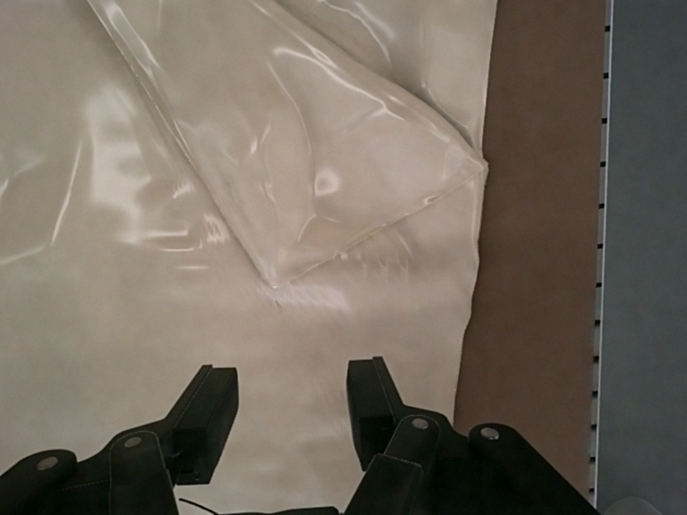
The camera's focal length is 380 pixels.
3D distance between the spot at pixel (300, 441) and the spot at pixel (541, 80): 16.2 inches
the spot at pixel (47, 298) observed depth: 12.7 inches
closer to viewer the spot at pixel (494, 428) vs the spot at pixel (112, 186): the spot at pixel (494, 428)
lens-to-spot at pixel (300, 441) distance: 15.0 inches
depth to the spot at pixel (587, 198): 14.2 inches
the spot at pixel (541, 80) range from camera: 13.3 inches
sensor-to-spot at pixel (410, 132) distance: 12.1 inches
